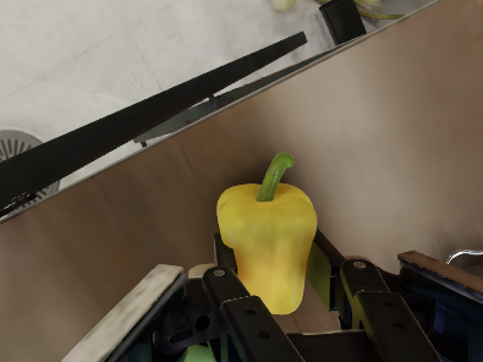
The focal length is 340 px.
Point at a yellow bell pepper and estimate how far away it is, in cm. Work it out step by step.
Position in the image: (270, 229)
Opposite edges: (251, 183), (300, 302)
Apparent size = sqrt((300 - 251)**2 + (302 - 183)**2) = 129 px
True size ~ 5.9 cm
Depth = focal length * true size / apparent size = 340 * 5.9 / 129 = 15.6 cm
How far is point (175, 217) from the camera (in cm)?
18.3
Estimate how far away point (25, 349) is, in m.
0.196
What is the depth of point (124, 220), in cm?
18.3
